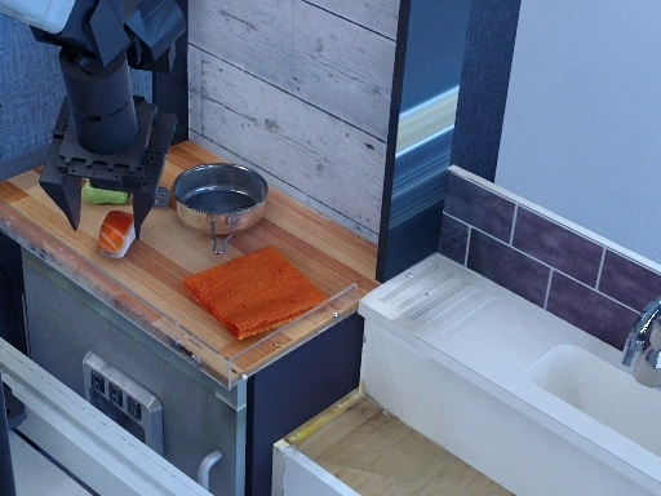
What's the camera's distance to the point at (181, 415)?
A. 1.79 m B. 1.20 m
B
What's the camera's distance to the silver pot seen at (234, 203)?
A. 1.31 m B. 2.03 m
A
What's the camera's distance to the orange cloth seen at (251, 301)?
A. 2.03 m B. 1.16 m
B
What's the camera's distance to the point at (332, 128)?
A. 2.31 m B. 4.30 m C. 0.66 m D. 1.24 m
D
What's the camera's distance to the point at (35, 178)?
A. 1.33 m B. 3.49 m C. 5.65 m D. 2.15 m
A
What's the camera's distance to the point at (653, 229)?
A. 1.71 m B. 3.42 m C. 0.86 m
A
How far is the point at (333, 351) from where the picture was taken?
A. 5.71 m B. 2.61 m C. 12.50 m D. 1.19 m
D
Tell me the distance between the camera and the point at (444, 136).
A. 1.17 m B. 2.35 m C. 0.58 m D. 4.73 m
A
